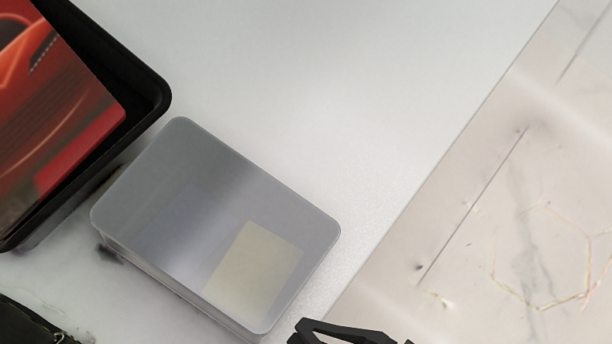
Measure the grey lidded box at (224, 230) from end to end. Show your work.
Physical size ≈ 20.3 cm
Edge pixels: (130, 164), (304, 285)
Size in the image = √((304 - 130)² + (285 - 164)²) = 212 px
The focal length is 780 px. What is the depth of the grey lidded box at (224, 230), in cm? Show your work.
Depth = focal length × physical size / size in the image = 780 × 20.3 / 212 = 74.7 cm
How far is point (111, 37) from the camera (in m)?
0.780
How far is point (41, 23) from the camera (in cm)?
77.8
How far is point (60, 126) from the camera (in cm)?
74.6
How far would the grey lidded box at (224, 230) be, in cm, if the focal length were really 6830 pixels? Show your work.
Depth = focal length × physical size / size in the image = 6830 × 20.3 / 212 = 654.0 cm
